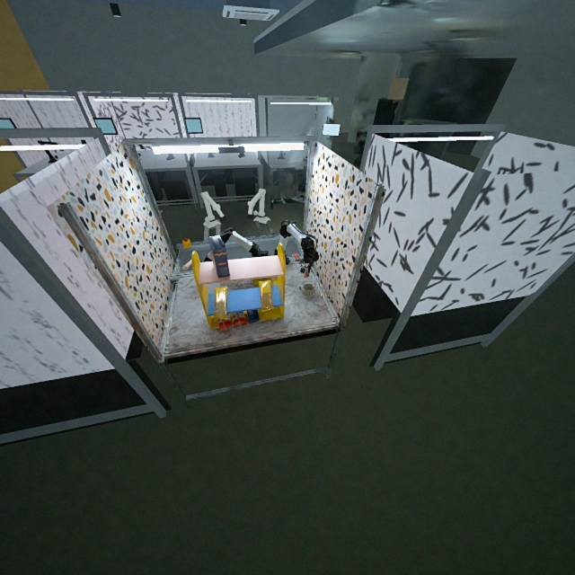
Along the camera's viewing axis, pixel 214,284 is 6 ft out.
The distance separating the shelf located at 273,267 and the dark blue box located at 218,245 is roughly 1 ft.
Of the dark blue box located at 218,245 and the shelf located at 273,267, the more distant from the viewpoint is the shelf.
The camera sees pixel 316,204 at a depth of 6 ft.
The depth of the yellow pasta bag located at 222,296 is 5 ft.
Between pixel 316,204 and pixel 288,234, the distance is 1 ft.
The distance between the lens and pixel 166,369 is 5 ft.
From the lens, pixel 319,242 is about 7 ft away.
